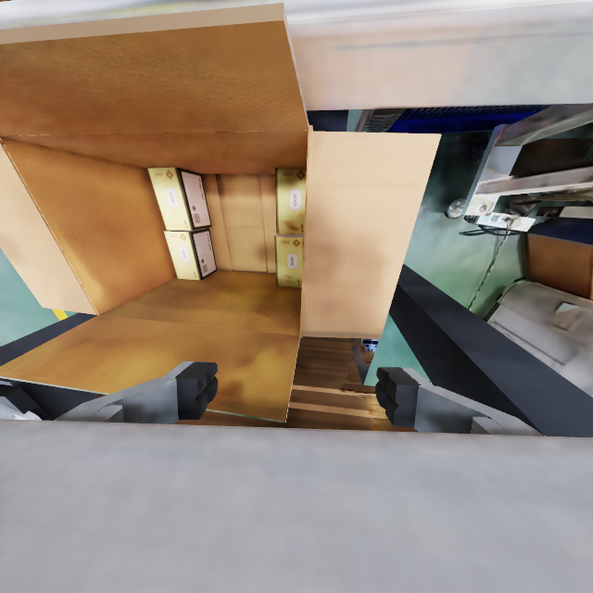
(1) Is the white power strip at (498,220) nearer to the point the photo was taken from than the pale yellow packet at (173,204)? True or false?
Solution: False.
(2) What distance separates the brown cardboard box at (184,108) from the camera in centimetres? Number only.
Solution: 12.8
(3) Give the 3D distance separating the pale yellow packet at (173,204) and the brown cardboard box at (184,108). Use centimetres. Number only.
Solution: 32.0
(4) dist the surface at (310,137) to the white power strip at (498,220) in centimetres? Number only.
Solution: 111.4
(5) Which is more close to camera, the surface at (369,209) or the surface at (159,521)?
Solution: surface at (159,521)
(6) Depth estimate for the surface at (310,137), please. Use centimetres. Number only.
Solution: 16.6
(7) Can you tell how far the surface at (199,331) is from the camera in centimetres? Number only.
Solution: 27.7
